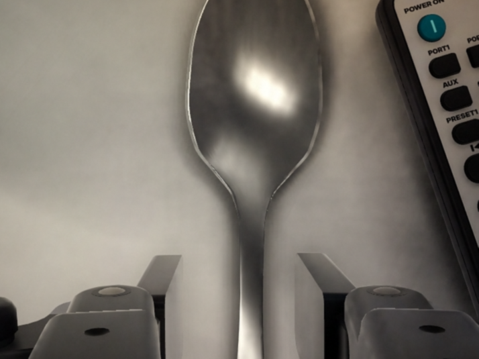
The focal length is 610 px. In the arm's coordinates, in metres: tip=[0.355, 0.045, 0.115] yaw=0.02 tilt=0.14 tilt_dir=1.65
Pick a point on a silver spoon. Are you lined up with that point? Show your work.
Silver spoon: pixel (274, 101)
Going straight down, the gripper lands at: (237, 287)
Error right in the picture: about 0.011 m
Error up in the picture: about 0.052 m
Picture right, in the arm's axes = (cos(yaw), sin(yaw)) = (cos(0.02), sin(0.02)) = (1.000, 0.020)
Picture up, in the arm's axes = (-sin(yaw), cos(yaw)) = (-0.020, 1.000)
Move = error right * picture right + error up * picture up = 0.011 * (1.000, 0.020) + 0.052 * (-0.020, 1.000) = (0.010, 0.052) m
Target = tip + move = (0.355, 0.045) + (0.010, 0.052) = (0.365, 0.097) m
Length of the move = sqrt(0.010^2 + 0.052^2) = 0.053 m
Lined up (within 0.02 m)? 0.053 >= 0.02, so no
